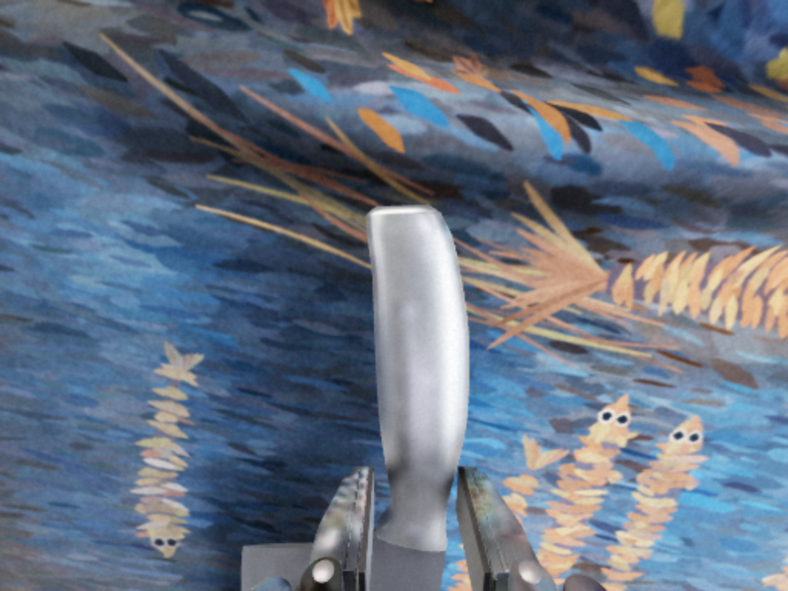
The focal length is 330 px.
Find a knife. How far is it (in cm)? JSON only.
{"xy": [422, 391], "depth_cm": 9.7}
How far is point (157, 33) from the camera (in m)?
0.102
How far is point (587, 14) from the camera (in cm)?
10.2
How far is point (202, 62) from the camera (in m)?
0.100
